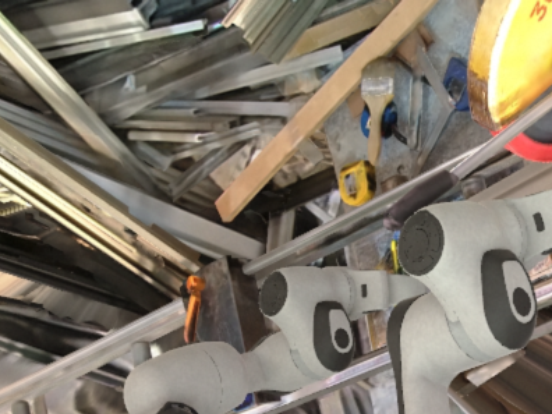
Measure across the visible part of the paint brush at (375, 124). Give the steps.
True size ≈ 19.0 cm
Edges: (373, 165), (379, 55)
Size in the image = sqrt((379 - 373)^2 + (165 - 55)^2) = 110 px
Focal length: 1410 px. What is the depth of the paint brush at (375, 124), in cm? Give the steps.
Distance from the camera = focal length * true size / size in the image = 1410 * 19.0 / 110 = 243.5 cm
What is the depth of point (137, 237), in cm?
261.7
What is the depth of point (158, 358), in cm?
194.0
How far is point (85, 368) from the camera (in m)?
2.908
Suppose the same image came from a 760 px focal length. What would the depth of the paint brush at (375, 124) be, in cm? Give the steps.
Distance from the camera = focal length * true size / size in the image = 760 * 19.0 / 110 = 131.3 cm
